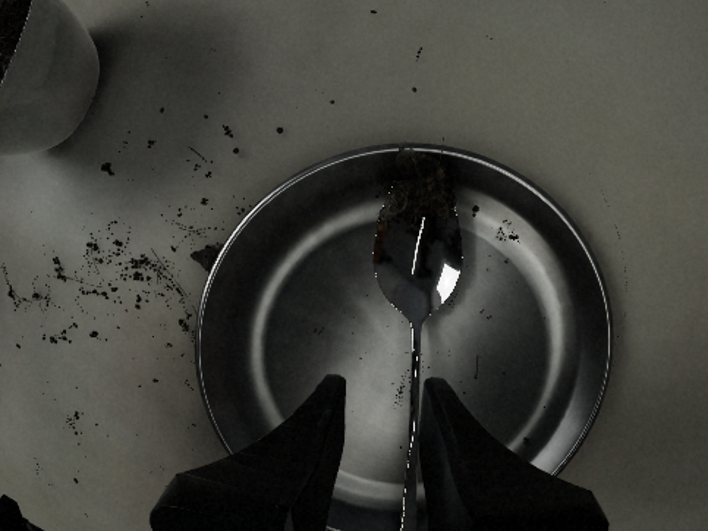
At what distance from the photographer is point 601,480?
0.186 meters

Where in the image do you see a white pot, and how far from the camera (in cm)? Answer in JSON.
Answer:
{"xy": [60, 97], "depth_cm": 15.4}

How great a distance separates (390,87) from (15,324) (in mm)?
286

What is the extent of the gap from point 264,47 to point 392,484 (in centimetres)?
23.8

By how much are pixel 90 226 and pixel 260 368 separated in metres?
0.128

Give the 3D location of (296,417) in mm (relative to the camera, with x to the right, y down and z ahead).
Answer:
(-14, 36, 91)

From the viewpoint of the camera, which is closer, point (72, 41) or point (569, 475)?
point (72, 41)

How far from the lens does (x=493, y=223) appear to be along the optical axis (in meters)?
0.176

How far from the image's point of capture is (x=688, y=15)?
0.516ft

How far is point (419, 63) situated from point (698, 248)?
0.191 metres

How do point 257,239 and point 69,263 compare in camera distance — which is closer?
point 257,239

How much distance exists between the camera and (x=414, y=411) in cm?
17.3

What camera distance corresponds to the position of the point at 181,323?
193 mm

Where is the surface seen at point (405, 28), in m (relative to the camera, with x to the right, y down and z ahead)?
(0.024, -0.119, 0.175)

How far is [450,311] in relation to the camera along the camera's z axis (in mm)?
183

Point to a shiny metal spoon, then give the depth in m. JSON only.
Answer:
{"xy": [427, 272], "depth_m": 0.179}

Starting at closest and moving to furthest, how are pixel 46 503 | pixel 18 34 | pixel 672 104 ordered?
pixel 18 34
pixel 672 104
pixel 46 503

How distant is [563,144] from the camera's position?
174 millimetres

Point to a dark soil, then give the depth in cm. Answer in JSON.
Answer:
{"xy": [419, 176], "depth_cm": 16.2}

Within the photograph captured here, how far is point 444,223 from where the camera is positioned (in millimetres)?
173
